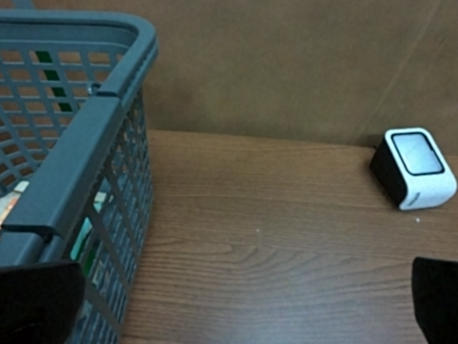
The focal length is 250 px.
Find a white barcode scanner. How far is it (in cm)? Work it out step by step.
Location: (407, 168)
Edge pixels: (386, 132), (435, 205)
Span in pixels = sqrt((435 - 386)^2 + (205 - 132)^2) = 88 px
Actual span: about 14.6 cm
Depth = focal length * actual span / span in pixels = 250 * 14.6 / 88 = 41.5 cm
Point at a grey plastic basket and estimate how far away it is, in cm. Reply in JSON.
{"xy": [68, 184], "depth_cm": 10.9}
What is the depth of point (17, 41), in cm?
28.3
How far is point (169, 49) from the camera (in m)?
0.444
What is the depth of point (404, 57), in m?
0.416
